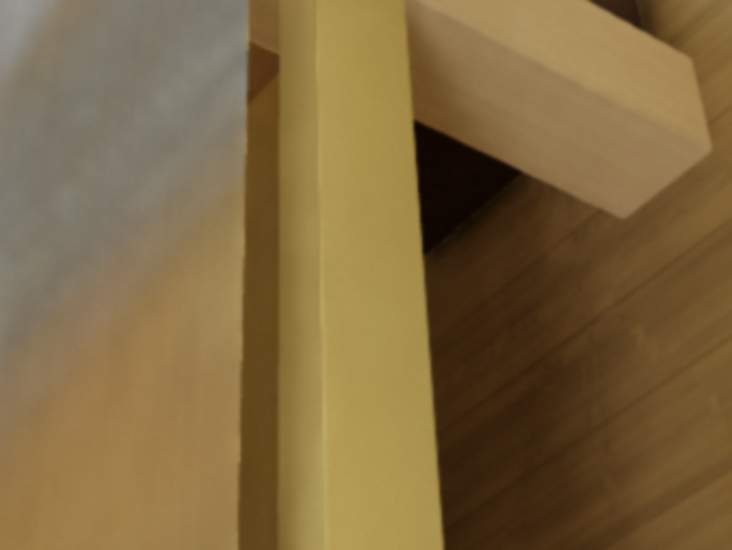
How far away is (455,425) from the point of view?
841mm

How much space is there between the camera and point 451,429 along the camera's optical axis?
2.765 ft

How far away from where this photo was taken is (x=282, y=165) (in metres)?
0.594

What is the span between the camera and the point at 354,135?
0.591 m

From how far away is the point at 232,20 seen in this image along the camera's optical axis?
0.588 meters

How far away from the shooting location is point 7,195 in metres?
0.478

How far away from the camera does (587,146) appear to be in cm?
73.6

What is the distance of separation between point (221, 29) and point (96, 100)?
7.6cm

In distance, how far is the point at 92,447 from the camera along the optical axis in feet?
1.473

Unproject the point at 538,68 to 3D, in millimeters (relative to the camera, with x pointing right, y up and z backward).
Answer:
(74, 89, -695)

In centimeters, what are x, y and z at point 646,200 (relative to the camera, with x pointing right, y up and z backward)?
(13.3, 3.6, -76.8)

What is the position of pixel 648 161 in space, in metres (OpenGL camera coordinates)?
(0.130, 0.053, -0.746)

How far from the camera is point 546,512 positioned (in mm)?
755

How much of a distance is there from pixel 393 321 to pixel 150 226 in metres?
0.093
